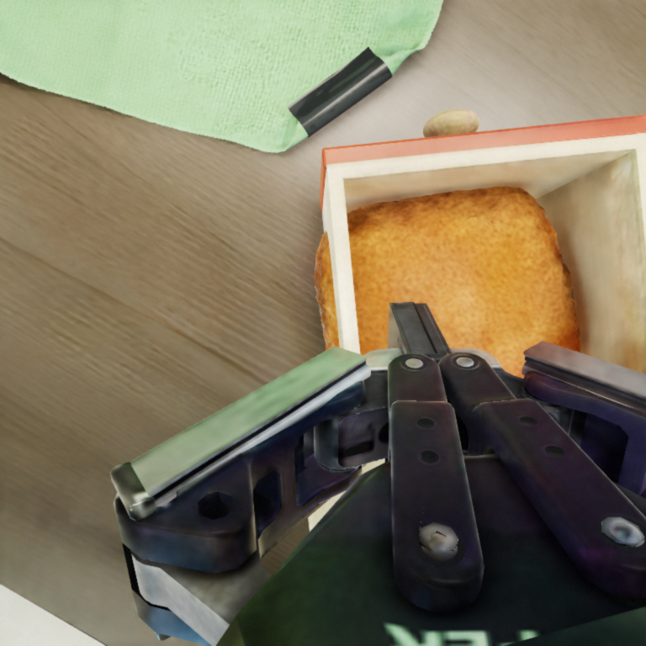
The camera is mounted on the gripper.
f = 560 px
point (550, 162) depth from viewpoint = 0.20 meters.
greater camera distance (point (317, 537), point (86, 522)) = Point (86, 522).
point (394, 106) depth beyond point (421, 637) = 0.21 meters.
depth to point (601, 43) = 0.28 meters.
